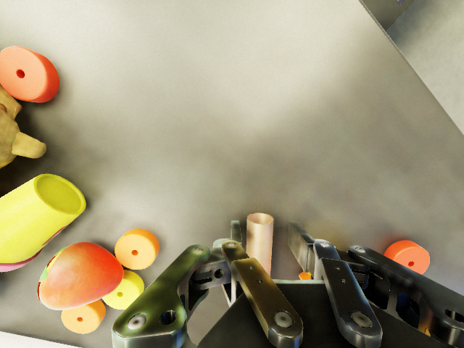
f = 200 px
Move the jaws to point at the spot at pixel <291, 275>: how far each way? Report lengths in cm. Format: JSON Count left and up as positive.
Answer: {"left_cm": -3.0, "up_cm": -5.0}
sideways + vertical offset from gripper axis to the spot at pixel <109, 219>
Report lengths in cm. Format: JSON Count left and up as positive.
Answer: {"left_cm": 13.2, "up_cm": 1.0}
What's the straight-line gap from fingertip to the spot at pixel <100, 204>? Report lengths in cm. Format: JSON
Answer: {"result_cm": 13.9}
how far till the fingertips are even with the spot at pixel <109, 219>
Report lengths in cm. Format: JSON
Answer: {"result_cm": 0.6}
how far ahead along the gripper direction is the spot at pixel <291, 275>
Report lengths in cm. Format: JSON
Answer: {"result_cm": 1.1}
